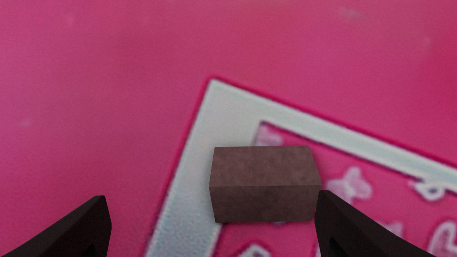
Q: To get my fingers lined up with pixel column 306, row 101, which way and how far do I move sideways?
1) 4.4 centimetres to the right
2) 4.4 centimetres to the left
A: 1
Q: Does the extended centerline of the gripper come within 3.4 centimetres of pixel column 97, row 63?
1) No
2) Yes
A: 1
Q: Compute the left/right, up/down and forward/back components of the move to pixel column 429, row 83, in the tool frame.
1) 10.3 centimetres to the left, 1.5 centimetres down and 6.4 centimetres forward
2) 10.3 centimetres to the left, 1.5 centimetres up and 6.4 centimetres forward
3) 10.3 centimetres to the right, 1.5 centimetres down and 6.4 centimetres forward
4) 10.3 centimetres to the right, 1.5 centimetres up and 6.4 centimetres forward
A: 4
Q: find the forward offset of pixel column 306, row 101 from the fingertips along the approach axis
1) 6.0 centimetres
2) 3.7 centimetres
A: 1
